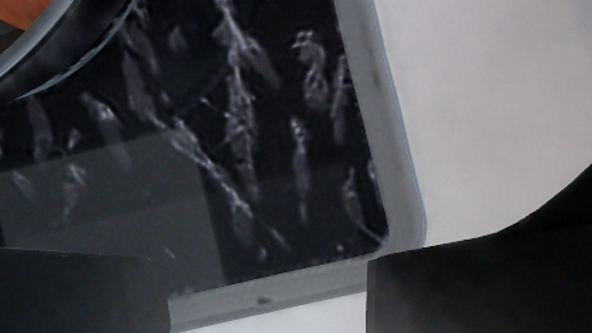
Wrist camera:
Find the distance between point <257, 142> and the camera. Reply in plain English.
Along the camera's viewing axis, point <257, 142> is 164 mm out.

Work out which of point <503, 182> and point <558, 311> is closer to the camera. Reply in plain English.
When point <503, 182> and point <558, 311> are compared by distance to the camera, the closer is point <558, 311>.

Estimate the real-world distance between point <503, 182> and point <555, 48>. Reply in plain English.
Point <503, 182> and point <555, 48> are 30 mm apart.

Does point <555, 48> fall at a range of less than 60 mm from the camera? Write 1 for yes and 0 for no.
0

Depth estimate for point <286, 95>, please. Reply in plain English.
The depth of point <286, 95> is 163 mm.

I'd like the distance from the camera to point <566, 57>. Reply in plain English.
The estimated depth of point <566, 57> from the camera is 158 mm.

